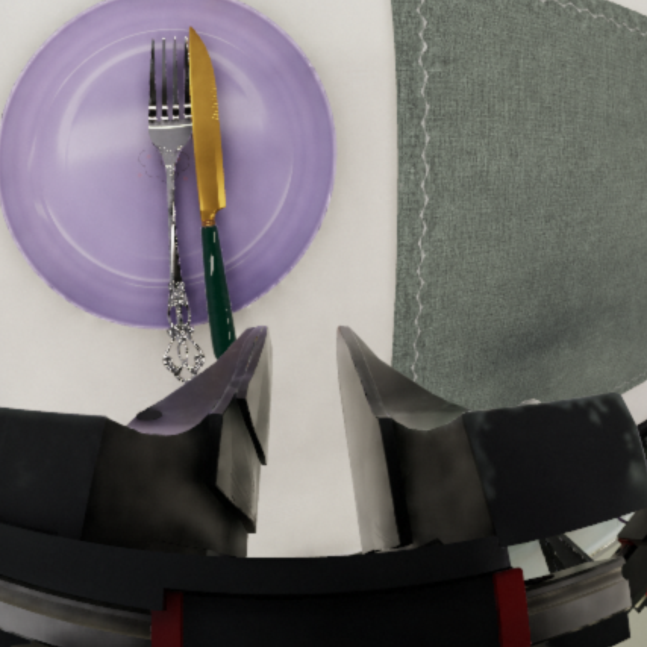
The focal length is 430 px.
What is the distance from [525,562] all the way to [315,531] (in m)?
0.582

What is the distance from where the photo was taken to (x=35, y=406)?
27.7 cm

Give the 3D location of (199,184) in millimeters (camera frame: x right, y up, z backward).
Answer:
(-69, 77, -220)

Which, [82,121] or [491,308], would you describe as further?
[491,308]

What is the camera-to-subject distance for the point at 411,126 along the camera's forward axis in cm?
25.9

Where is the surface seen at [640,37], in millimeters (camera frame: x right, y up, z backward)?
(315, 274, -266)

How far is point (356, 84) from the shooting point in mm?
239

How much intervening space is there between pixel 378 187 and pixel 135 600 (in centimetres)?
27.9

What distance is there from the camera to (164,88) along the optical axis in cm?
20.1

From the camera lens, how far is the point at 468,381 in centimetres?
38.4

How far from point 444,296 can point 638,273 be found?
290mm

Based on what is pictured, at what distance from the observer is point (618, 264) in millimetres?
387

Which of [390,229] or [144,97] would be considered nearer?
[144,97]

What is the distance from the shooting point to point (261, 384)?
12.0 cm

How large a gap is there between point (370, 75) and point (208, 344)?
0.704 feet

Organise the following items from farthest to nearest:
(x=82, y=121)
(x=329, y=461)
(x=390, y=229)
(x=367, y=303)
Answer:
(x=329, y=461) > (x=367, y=303) > (x=390, y=229) > (x=82, y=121)

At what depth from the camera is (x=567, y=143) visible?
0.299 m
